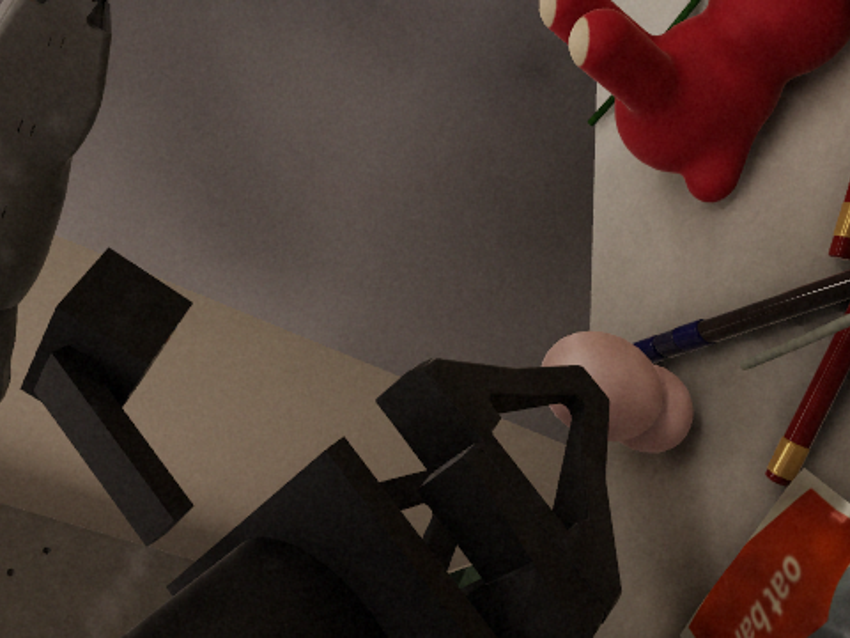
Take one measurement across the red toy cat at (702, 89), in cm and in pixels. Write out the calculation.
True span ≈ 7.2 cm
Opposite edges: (702, 12), (702, 201)
Span in the image = 201 - 12 = 189 px
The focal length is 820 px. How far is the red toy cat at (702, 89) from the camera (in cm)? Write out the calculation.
Depth = focal length × true span / span in the image = 820 × 7.2 / 189 = 31.2 cm
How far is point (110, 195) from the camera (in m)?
1.028
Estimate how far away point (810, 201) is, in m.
0.294
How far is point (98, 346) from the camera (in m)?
0.190
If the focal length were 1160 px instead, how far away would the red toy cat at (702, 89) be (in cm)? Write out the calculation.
Depth = focal length × true span / span in the image = 1160 × 7.2 / 189 = 44.2 cm
